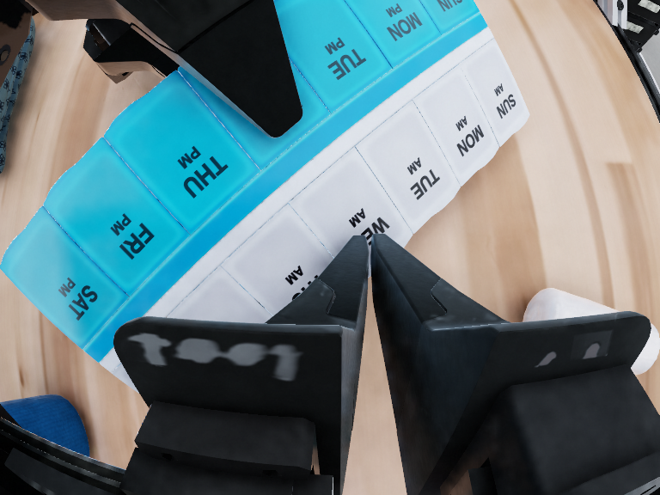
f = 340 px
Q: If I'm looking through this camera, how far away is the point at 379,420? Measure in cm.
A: 12.5 cm
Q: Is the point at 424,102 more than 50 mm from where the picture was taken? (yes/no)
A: yes
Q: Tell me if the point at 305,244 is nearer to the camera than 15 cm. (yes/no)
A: yes
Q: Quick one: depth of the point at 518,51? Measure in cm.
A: 15.7 cm
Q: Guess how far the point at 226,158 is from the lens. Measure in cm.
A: 8.7 cm
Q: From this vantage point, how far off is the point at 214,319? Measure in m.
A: 0.097 m
